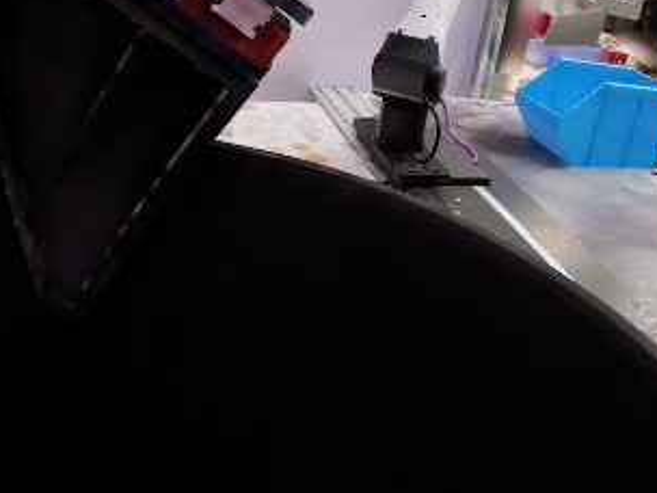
### Estimate the real-world distance between point x=550, y=286 and the blue container seen at x=569, y=120.
About 882 mm

### Estimate the real-world distance between point x=288, y=442 and point x=251, y=275.
About 49 mm

### Estimate the real-world distance between point x=295, y=182 and point x=556, y=91.
About 985 mm

### Estimate the real-world distance between point x=545, y=280 and point x=617, y=316.
About 15 mm

### Point x=617, y=316 closer than the blue container seen at x=569, y=120?
Yes

### How far does the camera sit from point x=288, y=442?
About 178 mm

